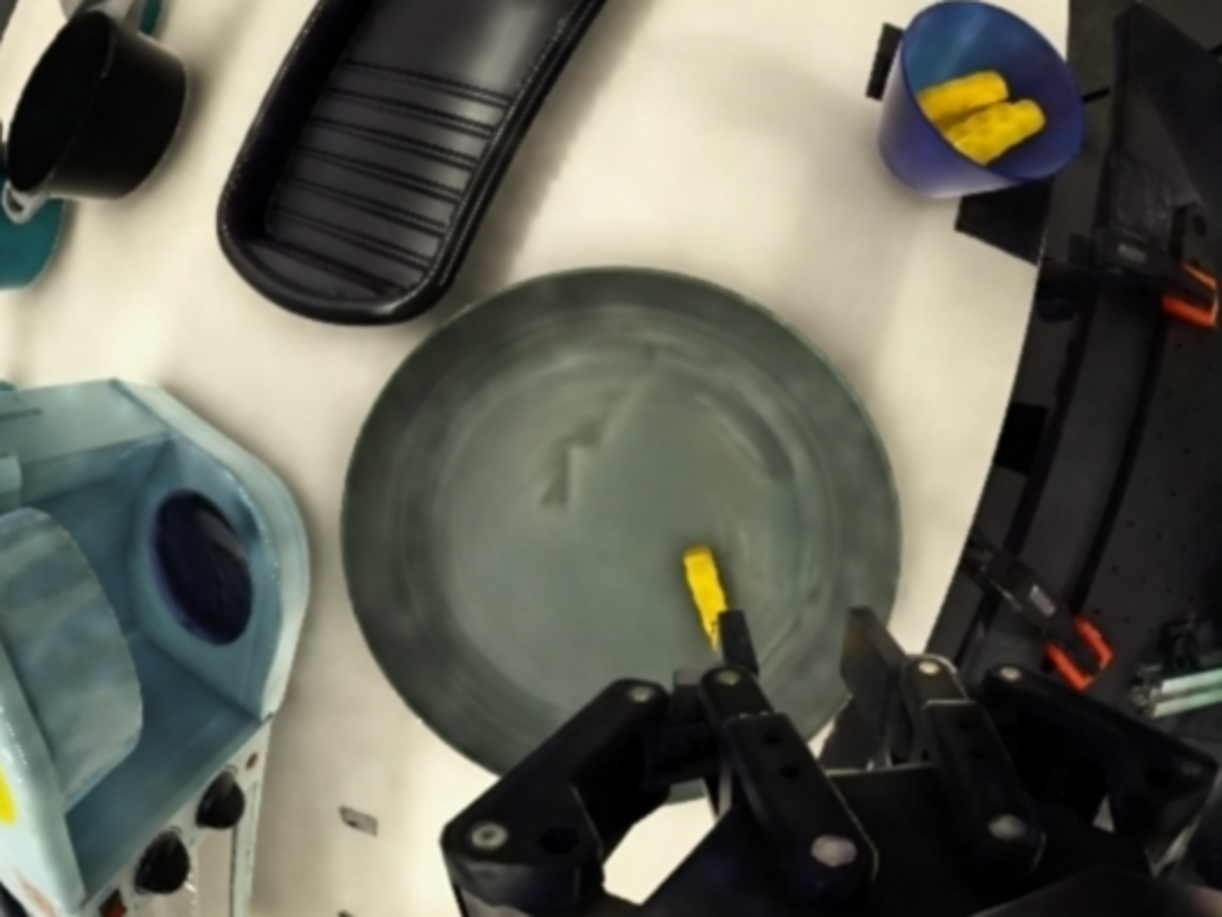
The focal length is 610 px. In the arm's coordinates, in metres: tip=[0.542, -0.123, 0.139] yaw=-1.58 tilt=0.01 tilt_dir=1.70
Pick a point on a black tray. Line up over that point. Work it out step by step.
Black tray: at (317, 178)
Spot straight below the gripper: (753, 538)
Gap right in the image ≈ -0.217 m
Gap up in the image ≈ 0.190 m
Image right, in the arm's axes = (cos(yaw), sin(yaw)) = (cos(-1.58), sin(-1.58)) = (-0.009, -1.000)
Image up, in the arm's axes = (-sin(yaw), cos(yaw)) = (1.000, -0.009)
Move = gap right · image right + gap up · image up = -0.217 · (-0.009, -1.000) + 0.190 · (1.000, -0.009) = (0.192, 0.215) m
Goal = tip + move = (0.542, -0.123) + (0.192, 0.215) = (0.734, 0.092) m
Distance to move = √(0.192² + 0.215²) = 0.288 m
Lined up already (within 0.02 m)? 0.288 ≥ 0.02, so no
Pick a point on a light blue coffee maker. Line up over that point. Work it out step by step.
Light blue coffee maker: at (168, 571)
Spot straight below the gripper: (753, 538)
Gap right in the image ≈ -0.311 m
Gap up in the image ≈ -0.009 m
Image right, in the arm's axes = (cos(yaw), sin(yaw)) = (cos(-1.58), sin(-1.58)) = (-0.009, -1.000)
Image up, in the arm's axes = (-sin(yaw), cos(yaw)) = (1.000, -0.009)
Move = gap right · image right + gap up · image up = -0.311 · (-0.009, -1.000) + (-0.009) · (1.000, -0.009) = (-0.006, 0.311) m
Goal = tip + move = (0.542, -0.123) + (-0.006, 0.311) = (0.536, 0.188) m
Distance to move = √((-0.006)² + 0.311²) = 0.311 m
Lined up already (within 0.02 m)? 0.311 ≥ 0.02, so no
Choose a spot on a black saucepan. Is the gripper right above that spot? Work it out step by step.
Black saucepan: at (110, 150)
Spot straight below the gripper: (753, 538)
Gap right in the image ≈ -0.342 m
Gap up in the image ≈ 0.233 m
Image right, in the arm's axes = (cos(yaw), sin(yaw)) = (cos(-1.58), sin(-1.58)) = (-0.009, -1.000)
Image up, in the arm's axes = (-sin(yaw), cos(yaw)) = (1.000, -0.009)
Move = gap right · image right + gap up · image up = -0.342 · (-0.009, -1.000) + 0.233 · (1.000, -0.009) = (0.236, 0.340) m
Goal = tip + move = (0.542, -0.123) + (0.236, 0.340) = (0.778, 0.217) m
Distance to move = √(0.236² + 0.340²) = 0.414 m
Lined up (within 0.02 m)? 0.414 ≥ 0.02, so no
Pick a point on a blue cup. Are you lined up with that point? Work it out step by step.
Blue cup: at (950, 50)
Spot straight below the gripper: (753, 538)
Gap right in the image ≈ 0.084 m
Gap up in the image ≈ 0.222 m
Image right, in the arm's axes = (cos(yaw), sin(yaw)) = (cos(-1.58), sin(-1.58)) = (-0.009, -1.000)
Image up, in the arm's axes = (-sin(yaw), cos(yaw)) = (1.000, -0.009)
Move = gap right · image right + gap up · image up = 0.084 · (-0.009, -1.000) + 0.222 · (1.000, -0.009) = (0.221, -0.086) m
Goal = tip + move = (0.542, -0.123) + (0.221, -0.086) = (0.763, -0.209) m
Distance to move = √(0.221² + (-0.086)²) = 0.237 m
Lined up (within 0.02 m)? 0.237 ≥ 0.02, so no
